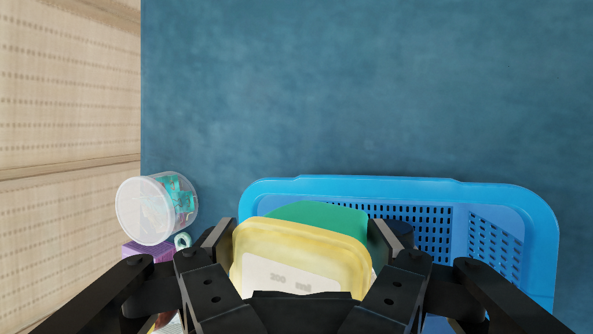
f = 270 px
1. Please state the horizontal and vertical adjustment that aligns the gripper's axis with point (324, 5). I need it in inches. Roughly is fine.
right by 1 inch; up by 8 inches
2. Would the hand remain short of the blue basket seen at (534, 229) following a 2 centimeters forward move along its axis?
yes
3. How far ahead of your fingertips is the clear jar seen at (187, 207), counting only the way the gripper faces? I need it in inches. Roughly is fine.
about 9 inches
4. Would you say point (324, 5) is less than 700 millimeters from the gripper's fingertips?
yes
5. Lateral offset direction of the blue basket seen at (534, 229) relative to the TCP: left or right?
right
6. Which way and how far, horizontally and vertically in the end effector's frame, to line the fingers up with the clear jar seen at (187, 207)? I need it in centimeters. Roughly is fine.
left by 17 centimeters; down by 7 centimeters
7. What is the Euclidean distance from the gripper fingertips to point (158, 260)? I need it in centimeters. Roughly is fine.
about 36 centimeters
